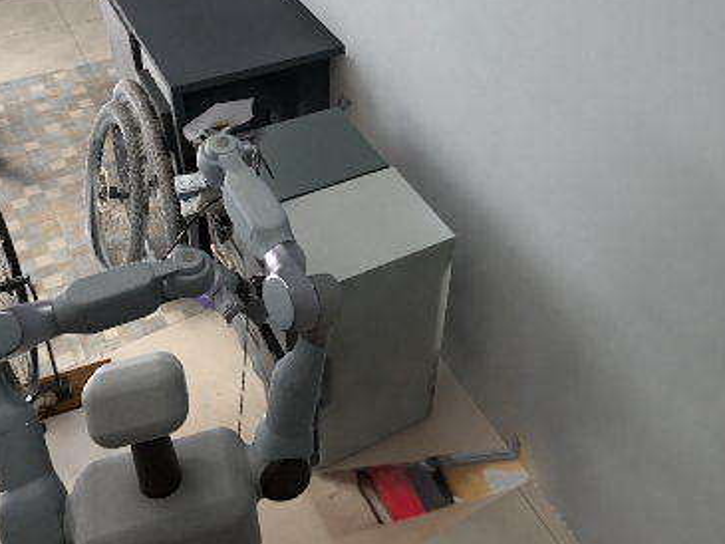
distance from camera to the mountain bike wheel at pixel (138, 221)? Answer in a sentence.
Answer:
The distance between the lens and the mountain bike wheel at pixel (138, 221) is 233 cm.
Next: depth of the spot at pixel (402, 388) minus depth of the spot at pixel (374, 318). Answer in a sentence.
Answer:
The spot at pixel (402, 388) sits deeper in the scene than the spot at pixel (374, 318), by 30 cm.
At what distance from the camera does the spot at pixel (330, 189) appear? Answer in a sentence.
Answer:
The spot at pixel (330, 189) is at a depth of 190 cm.
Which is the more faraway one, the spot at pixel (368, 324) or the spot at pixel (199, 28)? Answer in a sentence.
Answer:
Between the spot at pixel (368, 324) and the spot at pixel (199, 28), the object deeper in the scene is the spot at pixel (199, 28).
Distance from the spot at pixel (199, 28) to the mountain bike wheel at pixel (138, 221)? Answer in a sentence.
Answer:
Taking depth into account, the mountain bike wheel at pixel (138, 221) and the spot at pixel (199, 28) are 66 cm apart.
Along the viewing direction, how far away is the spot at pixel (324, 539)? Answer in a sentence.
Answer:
Measured from the camera, the spot at pixel (324, 539) is 211 cm away.
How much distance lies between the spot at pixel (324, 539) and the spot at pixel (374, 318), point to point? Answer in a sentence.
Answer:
The estimated distance from the spot at pixel (374, 318) to the spot at pixel (324, 539) is 67 cm.
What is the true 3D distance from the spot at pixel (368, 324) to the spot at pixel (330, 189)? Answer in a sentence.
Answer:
The distance of the spot at pixel (368, 324) from the spot at pixel (330, 189) is about 36 cm.
